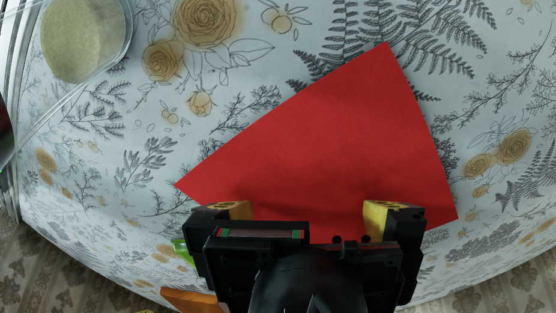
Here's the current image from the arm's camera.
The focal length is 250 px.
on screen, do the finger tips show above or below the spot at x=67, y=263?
The finger tips appear above the spot at x=67, y=263 in the picture.
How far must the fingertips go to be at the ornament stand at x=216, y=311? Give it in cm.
It measures 37.7 cm.
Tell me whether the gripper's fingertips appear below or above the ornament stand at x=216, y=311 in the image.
The gripper's fingertips appear above the ornament stand at x=216, y=311 in the image.
